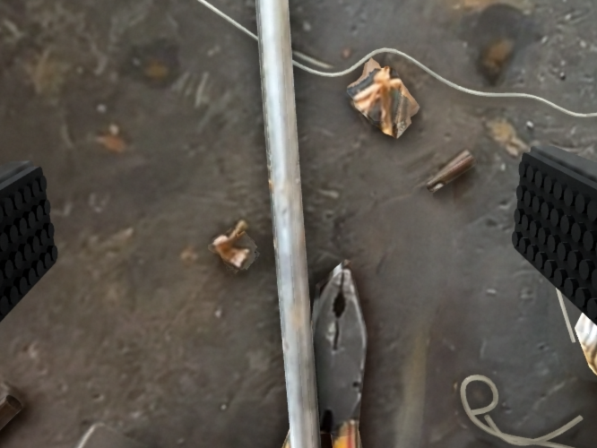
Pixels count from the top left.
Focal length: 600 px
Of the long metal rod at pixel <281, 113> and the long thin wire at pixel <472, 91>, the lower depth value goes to the long metal rod.
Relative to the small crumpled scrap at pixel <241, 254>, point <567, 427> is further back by 4.3cm.
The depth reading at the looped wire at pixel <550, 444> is 31.3cm.
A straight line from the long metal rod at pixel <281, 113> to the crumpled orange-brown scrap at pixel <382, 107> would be 5.3cm long.
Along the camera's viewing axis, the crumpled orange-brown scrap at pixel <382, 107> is 28.0cm out.
